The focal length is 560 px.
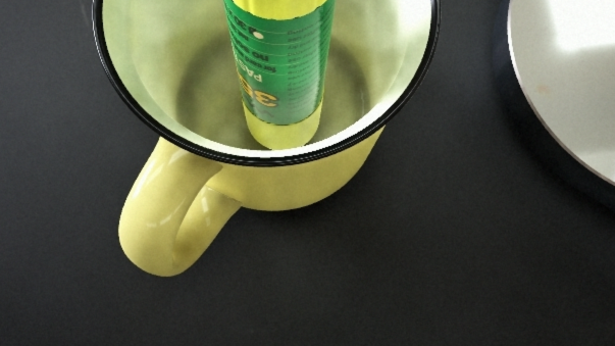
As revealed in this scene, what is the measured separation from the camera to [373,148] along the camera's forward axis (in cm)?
23.7

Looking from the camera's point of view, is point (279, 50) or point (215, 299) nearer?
point (279, 50)

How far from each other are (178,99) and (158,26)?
0.133 feet

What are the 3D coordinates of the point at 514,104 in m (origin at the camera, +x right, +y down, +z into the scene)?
(0.087, -0.029, 0.235)

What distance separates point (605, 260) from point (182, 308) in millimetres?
170

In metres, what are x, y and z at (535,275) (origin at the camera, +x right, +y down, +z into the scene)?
(0.092, 0.041, 0.225)

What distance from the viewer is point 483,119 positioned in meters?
0.242

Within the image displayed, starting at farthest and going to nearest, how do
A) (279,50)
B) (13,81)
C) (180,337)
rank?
(13,81) > (180,337) > (279,50)

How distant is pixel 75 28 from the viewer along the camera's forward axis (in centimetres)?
24.8

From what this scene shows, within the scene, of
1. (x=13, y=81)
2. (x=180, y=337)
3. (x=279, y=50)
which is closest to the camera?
(x=279, y=50)

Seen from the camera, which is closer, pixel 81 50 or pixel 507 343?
pixel 507 343

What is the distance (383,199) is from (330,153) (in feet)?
0.301

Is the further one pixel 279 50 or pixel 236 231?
pixel 236 231

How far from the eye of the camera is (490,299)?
0.222 m

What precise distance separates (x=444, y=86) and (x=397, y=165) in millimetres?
43

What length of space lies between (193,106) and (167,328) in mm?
88

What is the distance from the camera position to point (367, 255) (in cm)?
22.5

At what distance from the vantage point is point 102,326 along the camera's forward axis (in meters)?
0.214

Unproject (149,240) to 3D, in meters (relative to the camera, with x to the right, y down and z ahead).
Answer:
(-0.043, 0.018, 0.154)

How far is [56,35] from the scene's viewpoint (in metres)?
0.247

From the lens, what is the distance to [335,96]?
234 millimetres

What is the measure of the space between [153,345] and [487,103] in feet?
0.556

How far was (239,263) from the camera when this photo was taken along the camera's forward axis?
222 millimetres
